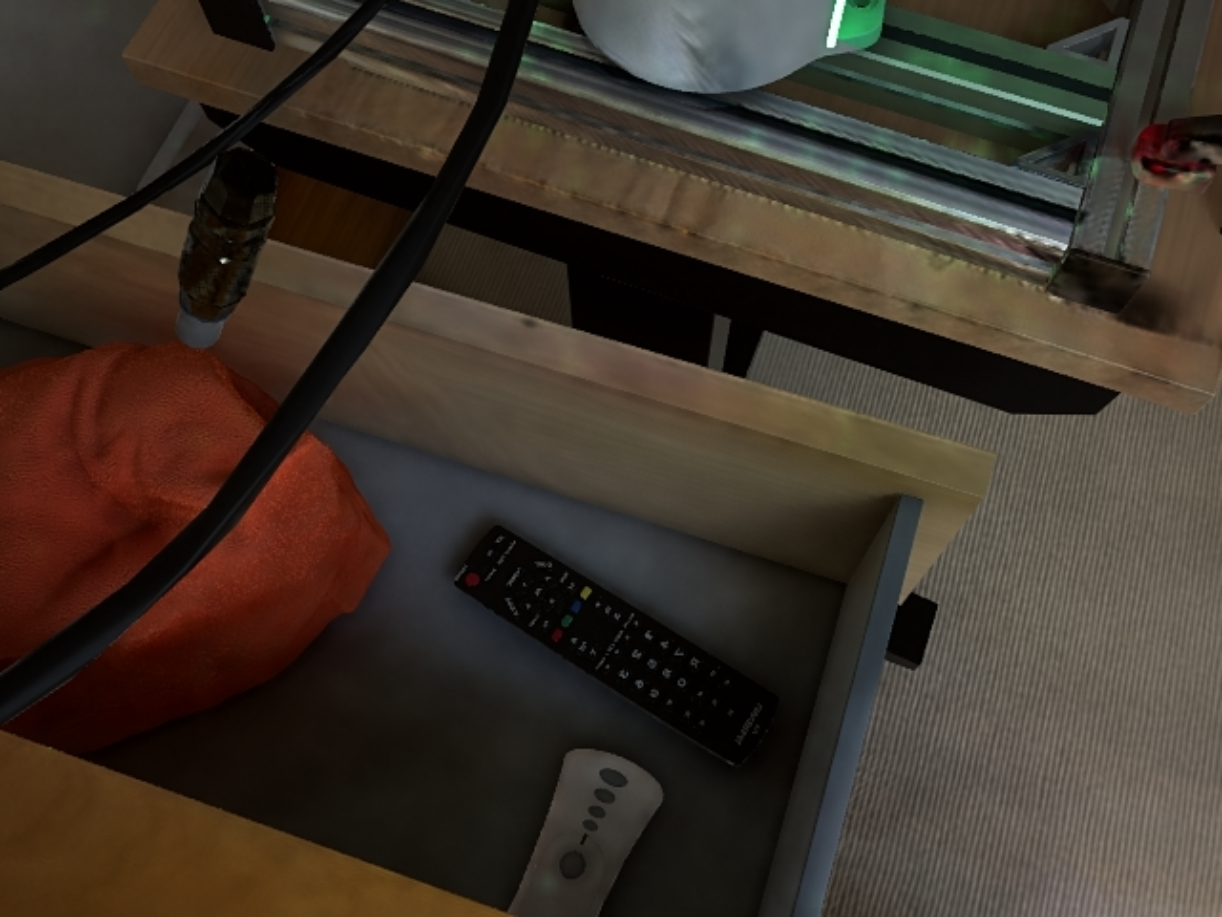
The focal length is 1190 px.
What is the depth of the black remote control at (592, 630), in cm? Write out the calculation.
True size ~ 20.8 cm
Edges: (470, 554), (763, 736)
Size in pixels = sqrt((763 - 470)**2 + (736 - 554)**2) = 345 px
Distance = focal length * true size / size in pixels = 1190 * 20.8 / 345 = 71.7 cm
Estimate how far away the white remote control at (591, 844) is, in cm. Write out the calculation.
True size ~ 4.8 cm
Edges: (543, 827), (625, 857)
Size in pixels = sqrt((625 - 543)**2 + (857 - 827)**2) = 87 px
Distance = focal length * true size / size in pixels = 1190 * 4.8 / 87 = 65.7 cm
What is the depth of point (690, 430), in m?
0.623
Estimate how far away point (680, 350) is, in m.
0.779
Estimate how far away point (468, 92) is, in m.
0.643
